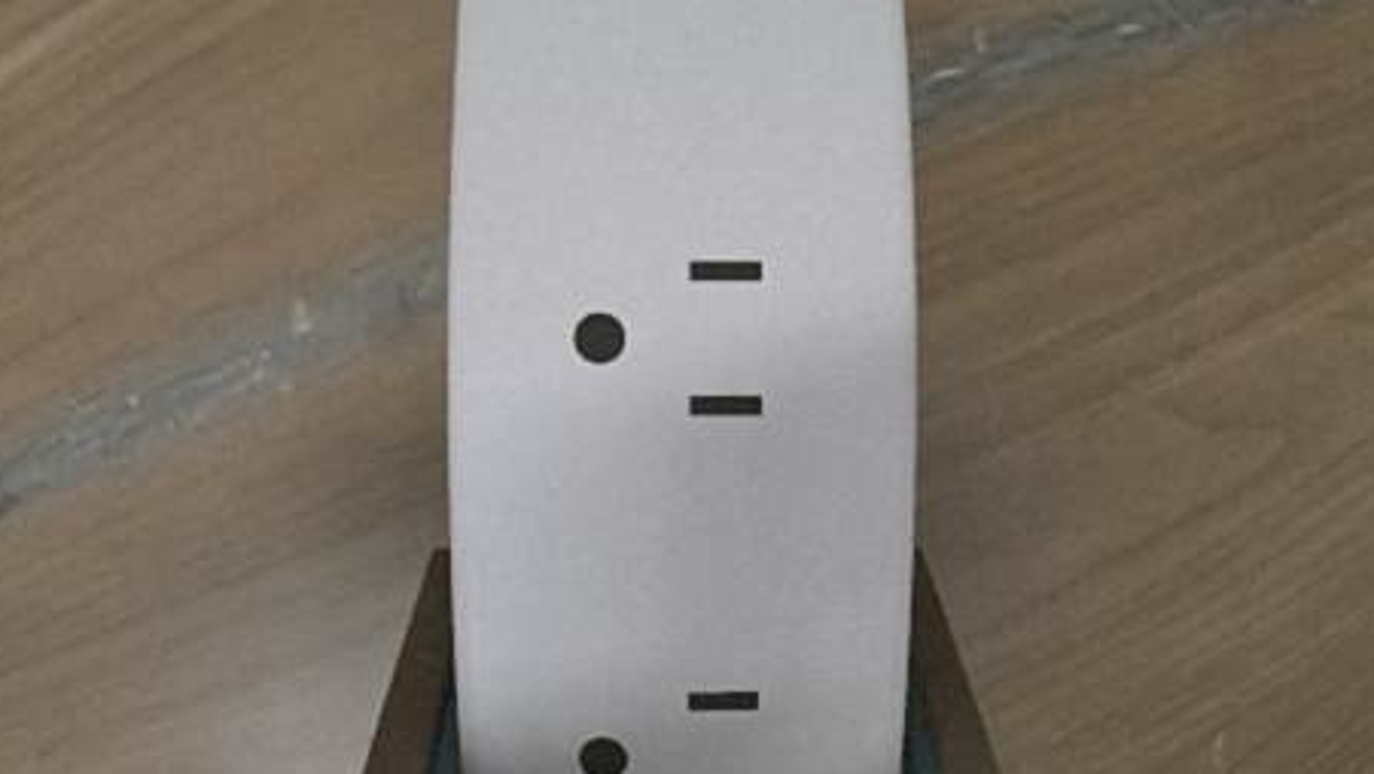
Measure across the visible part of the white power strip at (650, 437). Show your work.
True span: about 4.6 cm
Endpoints: (447, 437), (916, 437)
Apparent span = 916 - 447 = 469 px
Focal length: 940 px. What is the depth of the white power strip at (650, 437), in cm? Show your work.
Depth = focal length * true span / apparent span = 940 * 4.6 / 469 = 9.2 cm
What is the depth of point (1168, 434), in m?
0.19
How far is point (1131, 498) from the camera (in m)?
0.19
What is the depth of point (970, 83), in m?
0.18
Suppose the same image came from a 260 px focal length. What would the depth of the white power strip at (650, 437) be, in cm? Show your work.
Depth = focal length * true span / apparent span = 260 * 4.6 / 469 = 2.6 cm
